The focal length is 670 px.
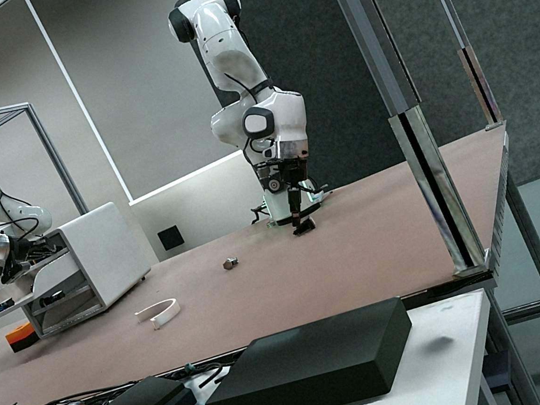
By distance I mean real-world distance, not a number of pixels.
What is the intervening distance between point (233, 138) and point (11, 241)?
2.352ft

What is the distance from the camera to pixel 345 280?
120.6 cm

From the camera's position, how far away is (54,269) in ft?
6.34

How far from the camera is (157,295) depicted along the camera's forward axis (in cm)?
194.9

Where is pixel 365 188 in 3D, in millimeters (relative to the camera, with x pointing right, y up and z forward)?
(290, 43, 2018)

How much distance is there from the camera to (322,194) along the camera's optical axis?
84.93 inches

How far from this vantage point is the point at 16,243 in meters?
1.92

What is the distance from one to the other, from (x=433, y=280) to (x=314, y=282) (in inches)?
13.14

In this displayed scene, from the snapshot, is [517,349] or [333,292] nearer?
[517,349]

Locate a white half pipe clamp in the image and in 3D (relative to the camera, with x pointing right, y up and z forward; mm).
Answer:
(169, 311), at (-238, -257, 1571)

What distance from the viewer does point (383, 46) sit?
910 millimetres

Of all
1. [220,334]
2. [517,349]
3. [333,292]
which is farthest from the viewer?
[220,334]

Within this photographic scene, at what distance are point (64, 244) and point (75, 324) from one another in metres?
0.42

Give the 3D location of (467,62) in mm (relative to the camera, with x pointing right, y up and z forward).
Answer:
(579, 412, 1964)

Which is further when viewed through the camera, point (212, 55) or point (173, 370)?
point (212, 55)

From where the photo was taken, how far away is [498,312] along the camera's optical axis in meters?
1.03

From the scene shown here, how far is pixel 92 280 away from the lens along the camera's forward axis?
203.5cm

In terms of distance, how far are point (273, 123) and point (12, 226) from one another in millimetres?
1232
